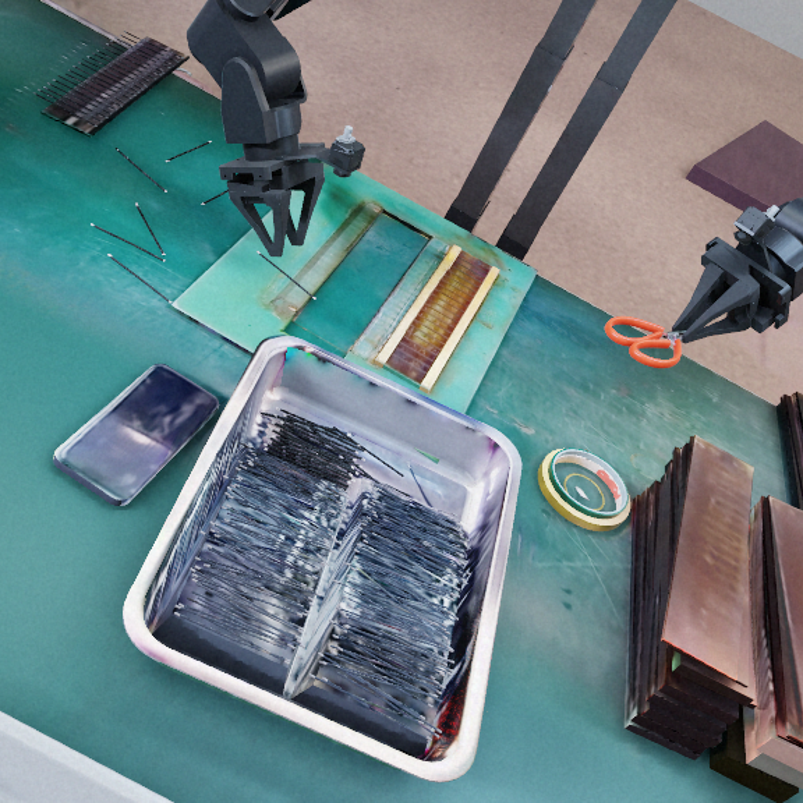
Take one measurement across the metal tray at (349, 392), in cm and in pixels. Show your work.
Real size ≈ 26.3 cm
Edges: (187, 481), (496, 624)
Apparent size = √((496 - 187)² + (624 - 481)²) = 340 px
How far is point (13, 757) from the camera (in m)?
0.62
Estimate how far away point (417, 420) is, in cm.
95.0
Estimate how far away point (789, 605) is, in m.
0.87
